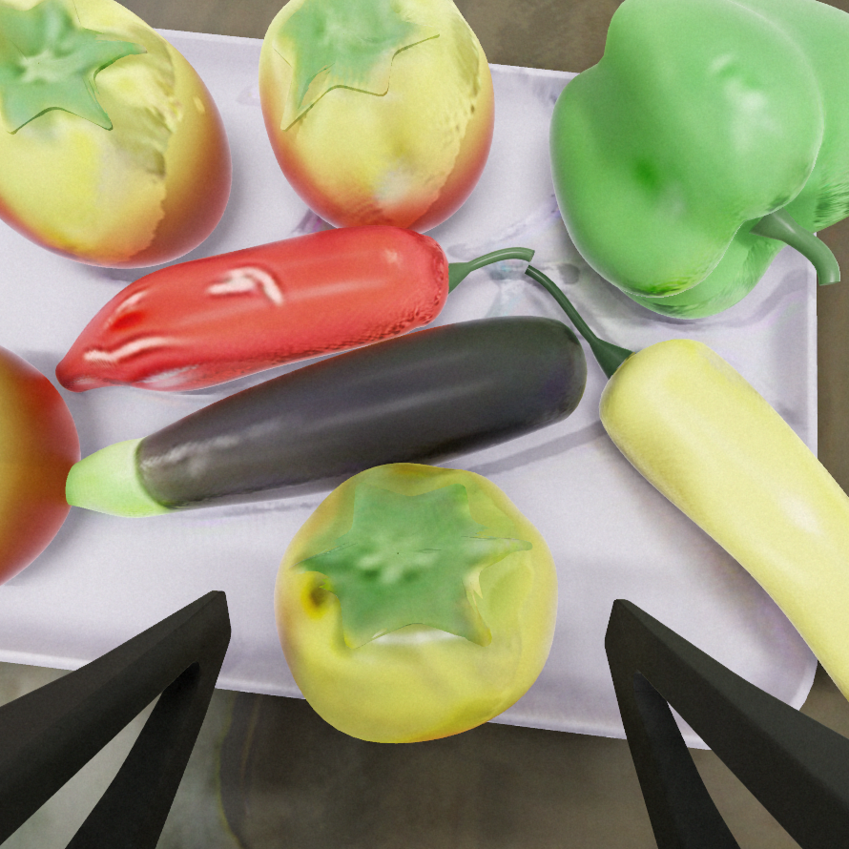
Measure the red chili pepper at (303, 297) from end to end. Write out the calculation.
Physical span ≈ 12.3 cm
Endpoints: (63, 358), (448, 261)
Span in pixels = √((448 − 63)² + (358 − 261)²) = 397 px
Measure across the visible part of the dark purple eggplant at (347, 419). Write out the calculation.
Physical span ≈ 15.2 cm
Endpoints: (65, 497), (584, 355)
Span in pixels = √((584 − 65)² + (497 − 355)²) = 538 px
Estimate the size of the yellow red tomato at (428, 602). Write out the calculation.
Physical span ≈ 6.0 cm
Endpoints: (274, 602), (558, 602)
Span in pixels = 558 − 274 = 284 px
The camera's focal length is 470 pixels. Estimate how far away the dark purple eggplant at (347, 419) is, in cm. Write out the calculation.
Distance = focal length × physical span ÷ span in pixels = 470 × 15.2 ÷ 538 = 13.3 cm
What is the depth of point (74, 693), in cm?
6.7
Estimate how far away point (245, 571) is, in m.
0.148
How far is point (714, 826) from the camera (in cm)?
8.0
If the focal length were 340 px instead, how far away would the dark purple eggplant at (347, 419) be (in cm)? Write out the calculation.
Distance = focal length × physical span ÷ span in pixels = 340 × 15.2 ÷ 538 = 9.6 cm
